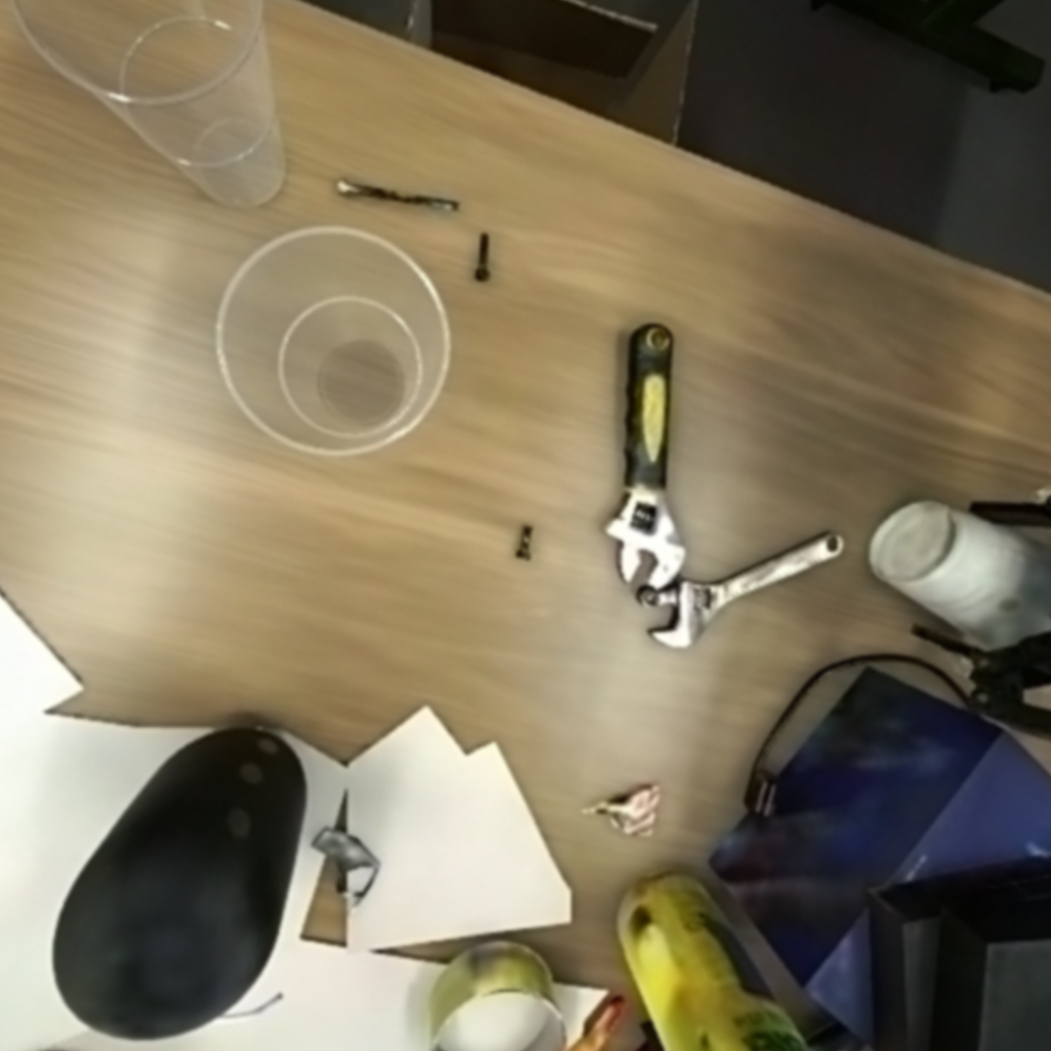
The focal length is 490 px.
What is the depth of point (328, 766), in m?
0.300
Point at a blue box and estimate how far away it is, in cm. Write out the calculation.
Pixel: (946, 798)
Edge pixels: (785, 966), (1013, 738)
Span in the image = √((1013 − 785)² + (966 − 738)²) = 322 px
Actual span ≈ 17.7 cm
Distance from the camera = focal length × actual span ÷ span in the image = 490 × 17.7 ÷ 322 = 26.9 cm
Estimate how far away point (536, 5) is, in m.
0.651
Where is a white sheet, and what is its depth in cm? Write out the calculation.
Pixel: (470, 868)
Edge pixels: (428, 706), (460, 936)
Span in the image = √((460 − 428)² + (936 − 706)²) = 232 px
Actual span ≈ 15.2 cm
Distance from the camera = focal length × actual span ÷ span in the image = 490 × 15.2 ÷ 232 = 32.1 cm
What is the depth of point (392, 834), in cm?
30.5
